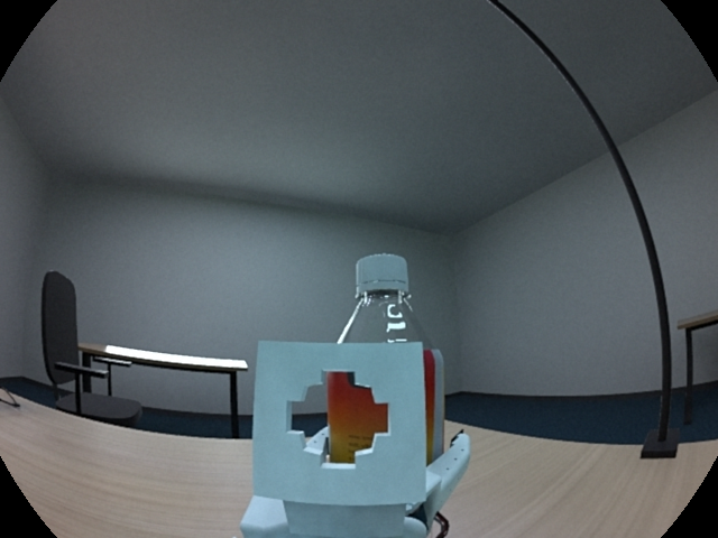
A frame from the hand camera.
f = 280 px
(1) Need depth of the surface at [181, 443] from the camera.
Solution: approx. 32.2 centimetres
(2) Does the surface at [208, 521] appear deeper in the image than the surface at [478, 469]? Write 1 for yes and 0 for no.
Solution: 0
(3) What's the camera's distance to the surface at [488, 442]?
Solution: approx. 35.6 centimetres
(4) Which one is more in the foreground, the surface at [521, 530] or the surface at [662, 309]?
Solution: the surface at [521, 530]
